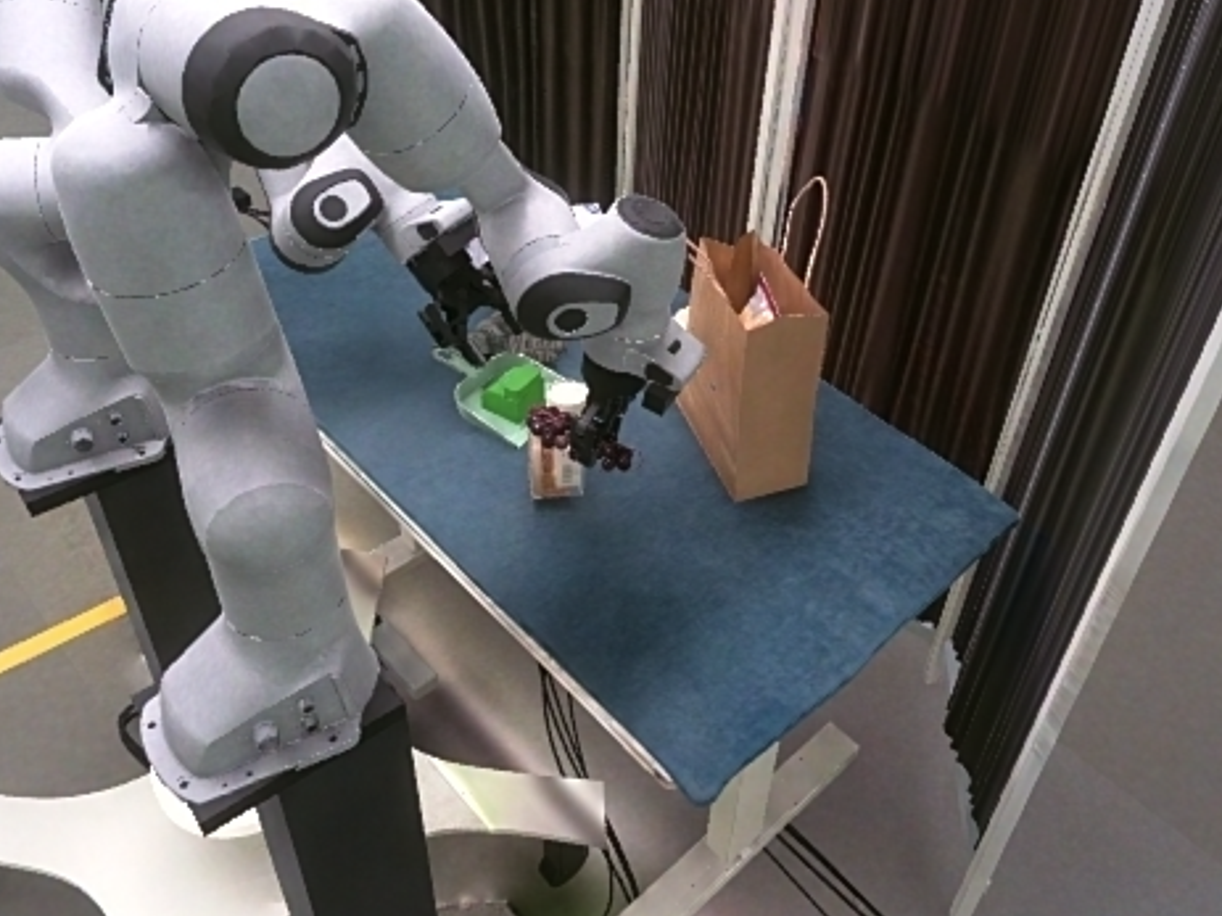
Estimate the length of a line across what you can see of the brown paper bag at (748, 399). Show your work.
Physical size ≈ 33.1 cm
Endpoints: (742, 501), (760, 240)
Apparent size = √((760 - 742)² + (501 - 240)²) = 262 px
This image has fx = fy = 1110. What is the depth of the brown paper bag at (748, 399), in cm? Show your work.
Distance from the camera = focal length · physical size / apparent size = 1110 · 33.1 / 262 = 140.2 cm
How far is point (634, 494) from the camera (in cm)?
139.8
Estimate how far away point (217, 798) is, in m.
1.020
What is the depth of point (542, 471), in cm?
132.5
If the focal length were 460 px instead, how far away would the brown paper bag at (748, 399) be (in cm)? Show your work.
Distance from the camera = focal length · physical size / apparent size = 460 · 33.1 / 262 = 58.1 cm
